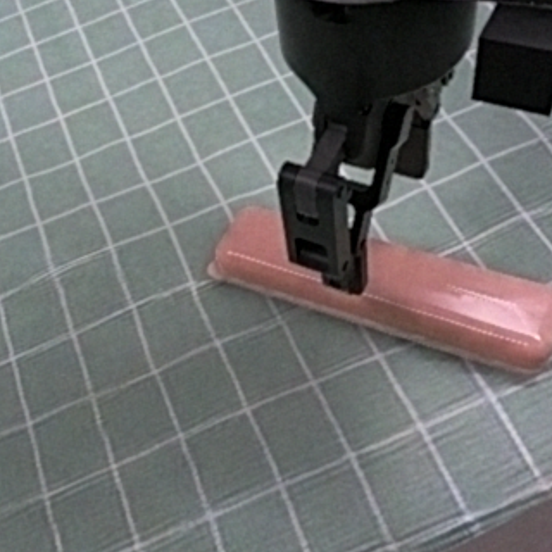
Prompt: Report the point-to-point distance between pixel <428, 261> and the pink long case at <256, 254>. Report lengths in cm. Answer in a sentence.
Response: The distance of pixel <428, 261> from the pink long case at <256, 254> is about 9.5 cm.

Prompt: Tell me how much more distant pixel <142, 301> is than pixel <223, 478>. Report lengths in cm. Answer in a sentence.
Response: How much farther pixel <142, 301> is than pixel <223, 478> from the camera: 7.5 cm.

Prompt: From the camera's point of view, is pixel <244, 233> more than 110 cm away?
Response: No.

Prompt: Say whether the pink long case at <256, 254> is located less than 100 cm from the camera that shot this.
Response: Yes.

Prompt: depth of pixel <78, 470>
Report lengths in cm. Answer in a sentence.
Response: The camera sees pixel <78, 470> at a depth of 42.4 cm.

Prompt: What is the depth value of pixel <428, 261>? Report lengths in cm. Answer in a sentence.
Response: The camera's distance to pixel <428, 261> comes out to 44.8 cm.

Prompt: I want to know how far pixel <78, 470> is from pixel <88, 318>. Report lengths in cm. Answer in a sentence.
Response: Measured point to point, pixel <78, 470> and pixel <88, 318> are 9.9 cm apart.

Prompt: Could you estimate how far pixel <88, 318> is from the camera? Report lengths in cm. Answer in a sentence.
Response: From where the picture was taken, pixel <88, 318> is about 48.4 cm away.

